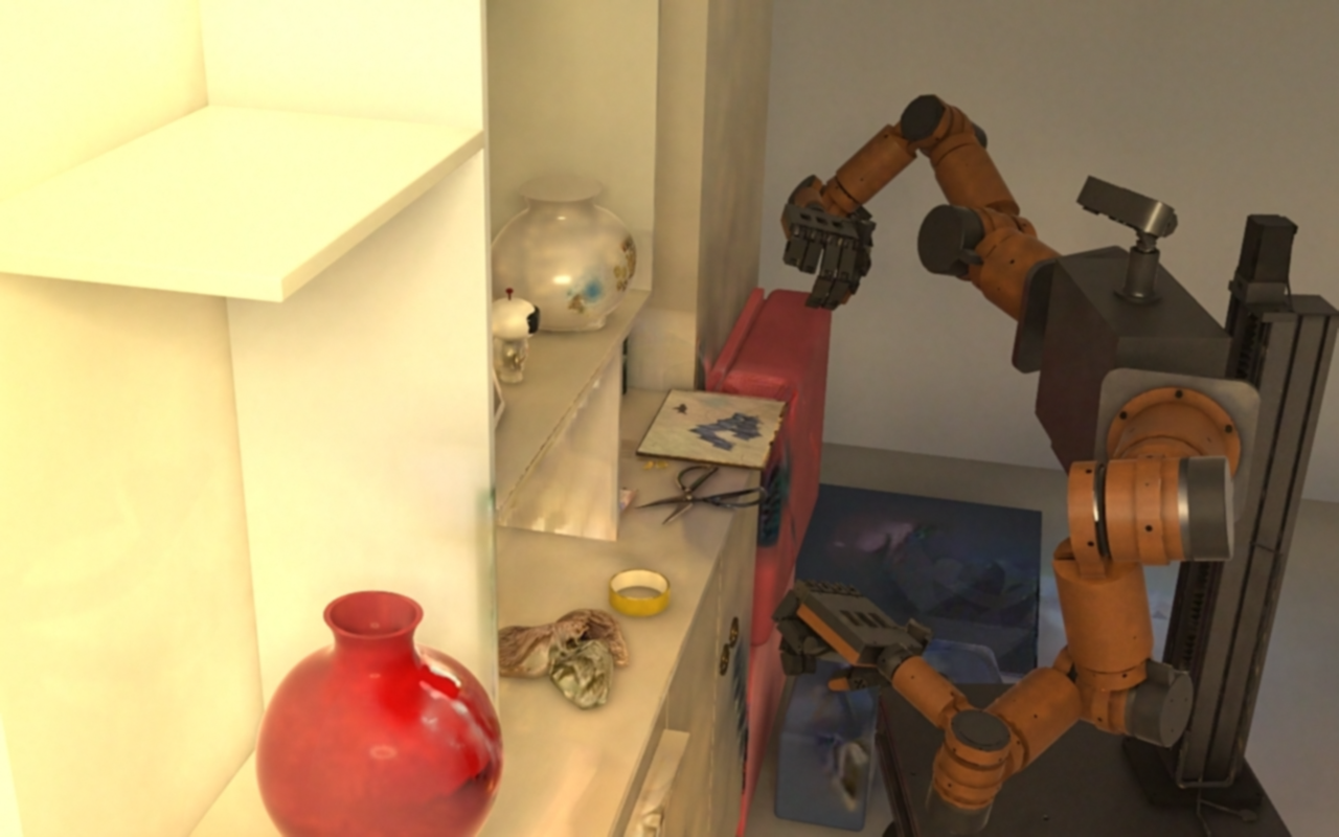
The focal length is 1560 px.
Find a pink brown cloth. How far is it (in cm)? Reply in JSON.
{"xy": [521, 660], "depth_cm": 188.9}
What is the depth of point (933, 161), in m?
2.93
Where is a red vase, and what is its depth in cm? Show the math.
Location: (395, 718)
Edges: (263, 713), (496, 713)
Span in the image = 496 - 263 = 233 px
Physical span: about 21.0 cm
Distance from the camera = focal length * physical span / span in the image = 1560 * 21.0 / 233 = 140.6 cm
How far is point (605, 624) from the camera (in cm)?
198.7
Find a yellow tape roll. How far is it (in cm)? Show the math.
Location: (625, 579)
Edges: (608, 592), (669, 592)
Span in the image = 669 - 608 = 61 px
Physical span: about 7.9 cm
Distance from the camera = focal length * physical span / span in the image = 1560 * 7.9 / 61 = 202.0 cm
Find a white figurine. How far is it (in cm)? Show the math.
Location: (518, 322)
Edges: (516, 298), (516, 382)
Span in the image = 382 - 298 = 84 px
Physical span: about 10.3 cm
Distance from the camera = focal length * physical span / span in the image = 1560 * 10.3 / 84 = 191.3 cm
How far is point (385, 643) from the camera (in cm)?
137.0
